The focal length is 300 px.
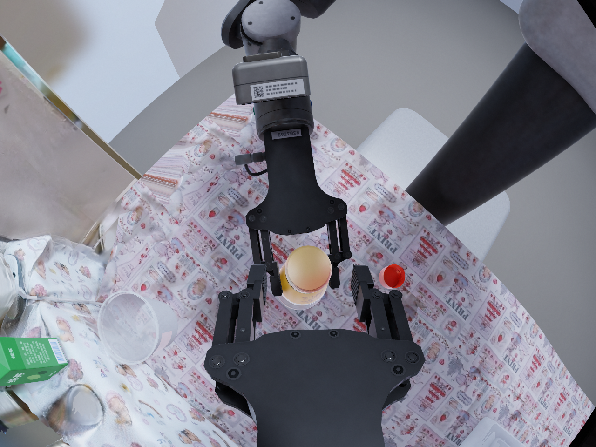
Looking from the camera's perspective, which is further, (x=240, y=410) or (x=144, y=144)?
(x=144, y=144)

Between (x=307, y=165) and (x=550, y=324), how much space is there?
129.6 centimetres

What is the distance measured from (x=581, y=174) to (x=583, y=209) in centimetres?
21.2

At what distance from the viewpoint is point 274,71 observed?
0.144m

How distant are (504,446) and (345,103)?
1.195 metres

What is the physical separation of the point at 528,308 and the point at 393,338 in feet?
3.861

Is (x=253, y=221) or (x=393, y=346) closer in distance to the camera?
(x=393, y=346)

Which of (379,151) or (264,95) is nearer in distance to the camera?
(264,95)

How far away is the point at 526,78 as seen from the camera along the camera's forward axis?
0.727 feet

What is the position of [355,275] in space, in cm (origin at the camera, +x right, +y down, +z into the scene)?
(3.3, 2.9, 16.4)

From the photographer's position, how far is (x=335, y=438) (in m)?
0.079

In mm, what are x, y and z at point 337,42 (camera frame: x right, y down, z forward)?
(188, -855, 1213)

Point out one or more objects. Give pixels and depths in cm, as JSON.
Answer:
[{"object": "green drink carton", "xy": [14, 361], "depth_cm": 18.7}, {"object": "translucent plastic cup", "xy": [148, 328], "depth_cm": 43.5}]

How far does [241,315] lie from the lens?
0.435 ft

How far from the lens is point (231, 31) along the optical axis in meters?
0.272

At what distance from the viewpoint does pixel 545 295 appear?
35.46 inches

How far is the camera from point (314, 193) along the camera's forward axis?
10.23 inches

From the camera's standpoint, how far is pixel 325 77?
1148 mm
